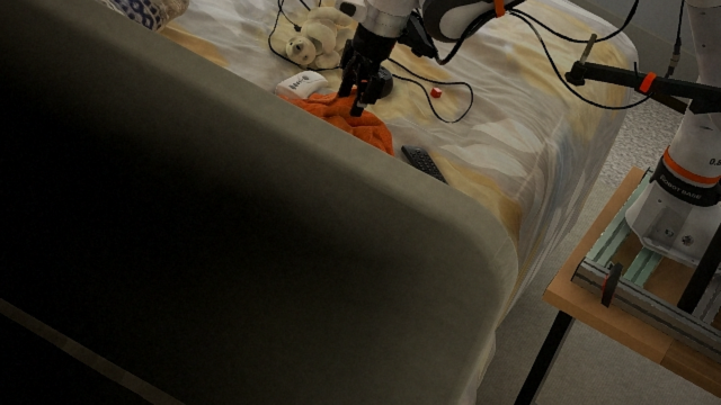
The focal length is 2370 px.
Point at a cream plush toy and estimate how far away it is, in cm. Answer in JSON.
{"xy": [326, 44], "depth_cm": 477.6}
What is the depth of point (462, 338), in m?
3.39
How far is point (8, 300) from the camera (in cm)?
379.4
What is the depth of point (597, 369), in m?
5.51
